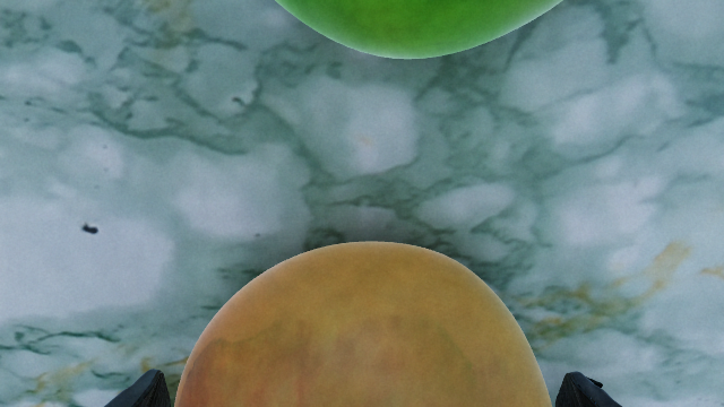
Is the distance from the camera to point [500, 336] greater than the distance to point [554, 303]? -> No.
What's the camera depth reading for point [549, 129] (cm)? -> 9.9 cm.
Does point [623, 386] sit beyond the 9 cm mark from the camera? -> Yes.
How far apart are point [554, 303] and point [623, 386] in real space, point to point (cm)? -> 3.6 cm.
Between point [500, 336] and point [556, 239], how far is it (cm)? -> 5.2 cm.
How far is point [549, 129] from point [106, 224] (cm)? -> 11.4 cm.
